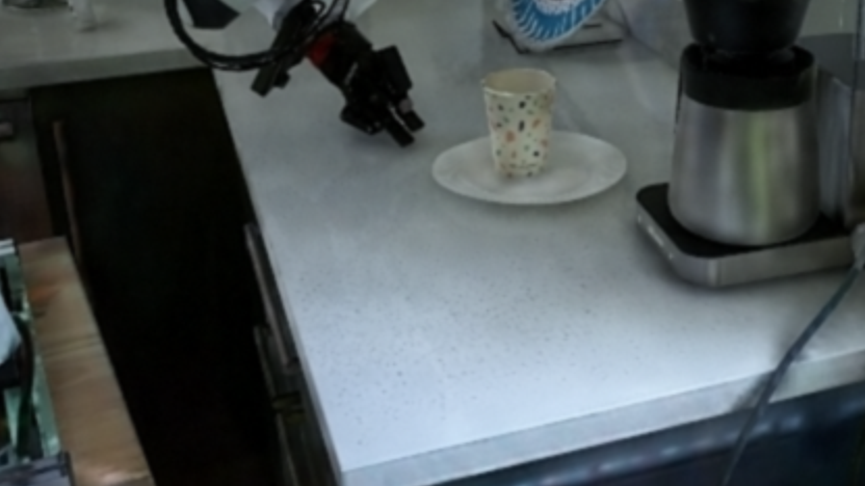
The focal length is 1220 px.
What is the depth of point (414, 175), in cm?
143.8
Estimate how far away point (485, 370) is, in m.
1.06
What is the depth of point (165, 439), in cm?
211.5
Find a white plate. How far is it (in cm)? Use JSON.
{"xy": [581, 167], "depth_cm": 145.7}
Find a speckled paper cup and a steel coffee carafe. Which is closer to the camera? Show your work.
Speckled paper cup: pixel (510, 104), depth ≈ 138.1 cm
Steel coffee carafe: pixel (759, 111), depth ≈ 114.6 cm
Compare the depths: 114.6 < 138.1
Closer to the camera: steel coffee carafe
